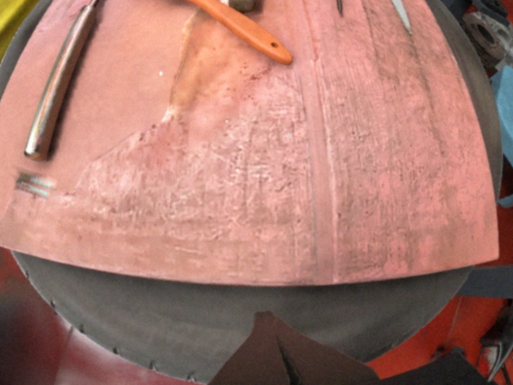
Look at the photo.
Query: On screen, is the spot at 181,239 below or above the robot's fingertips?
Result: The spot at 181,239 appears above the robot's fingertips in the image.
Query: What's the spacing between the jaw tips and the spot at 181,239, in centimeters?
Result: 6.3 centimetres, roughly.
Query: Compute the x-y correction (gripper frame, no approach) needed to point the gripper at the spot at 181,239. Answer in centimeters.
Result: In gripper coordinates, pointing the fingers straight at the spot at 181,239 calls for a shift of 4.4 centimetres left and 3.2 centimetres up.
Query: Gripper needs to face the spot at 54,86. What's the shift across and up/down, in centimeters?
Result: Needs 14.5 centimetres left and 13.0 centimetres up to point at the spot at 54,86.
